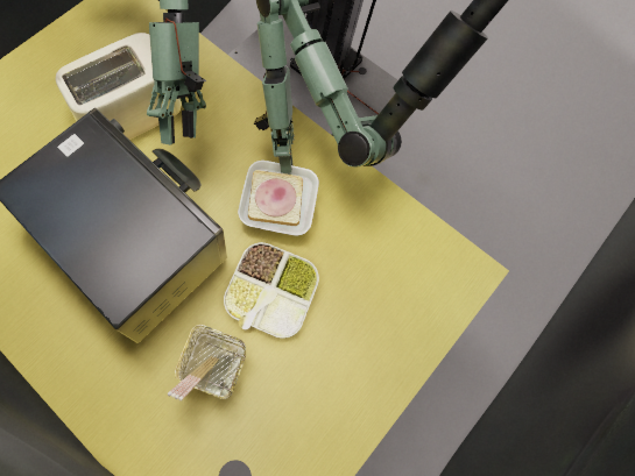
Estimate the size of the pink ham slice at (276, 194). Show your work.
Physical size ≈ 8.8 cm
Edges: (261, 211), (289, 182)
Size in pixels = sqrt((289 - 261)^2 + (211 - 182)^2) = 40 px
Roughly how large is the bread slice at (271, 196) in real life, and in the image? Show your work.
Physical size ≈ 10.7 cm
Edges: (250, 194), (301, 201)
Size in pixels = sqrt((301 - 250)^2 + (201 - 194)^2) = 51 px
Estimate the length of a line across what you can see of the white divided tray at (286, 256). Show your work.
Physical size ≈ 16.3 cm
Edges: (234, 274), (309, 306)
Size in pixels = sqrt((309 - 234)^2 + (306 - 274)^2) = 82 px
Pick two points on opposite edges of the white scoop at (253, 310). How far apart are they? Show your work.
Physical size ≈ 9.9 cm
Edges: (240, 327), (273, 288)
Size in pixels = sqrt((273 - 240)^2 + (327 - 288)^2) = 51 px
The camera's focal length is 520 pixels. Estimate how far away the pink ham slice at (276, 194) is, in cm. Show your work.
Depth = focal length * physical size / size in pixels = 520 * 8.8 / 40 = 114.4 cm
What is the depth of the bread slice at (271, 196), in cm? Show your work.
Depth = focal length * physical size / size in pixels = 520 * 10.7 / 51 = 109.1 cm
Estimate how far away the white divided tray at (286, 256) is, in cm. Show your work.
Depth = focal length * physical size / size in pixels = 520 * 16.3 / 82 = 103.4 cm
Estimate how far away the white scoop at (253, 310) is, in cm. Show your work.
Depth = focal length * physical size / size in pixels = 520 * 9.9 / 51 = 100.9 cm
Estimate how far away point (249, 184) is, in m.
1.09
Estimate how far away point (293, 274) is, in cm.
103.9
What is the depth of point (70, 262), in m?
0.86
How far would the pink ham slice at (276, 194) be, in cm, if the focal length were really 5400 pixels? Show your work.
Depth = focal length * physical size / size in pixels = 5400 * 8.8 / 40 = 1188.0 cm
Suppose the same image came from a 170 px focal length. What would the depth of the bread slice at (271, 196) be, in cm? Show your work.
Depth = focal length * physical size / size in pixels = 170 * 10.7 / 51 = 35.7 cm
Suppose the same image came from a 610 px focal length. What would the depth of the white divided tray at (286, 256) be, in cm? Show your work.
Depth = focal length * physical size / size in pixels = 610 * 16.3 / 82 = 121.3 cm
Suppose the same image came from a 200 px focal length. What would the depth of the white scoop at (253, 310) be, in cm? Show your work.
Depth = focal length * physical size / size in pixels = 200 * 9.9 / 51 = 38.8 cm
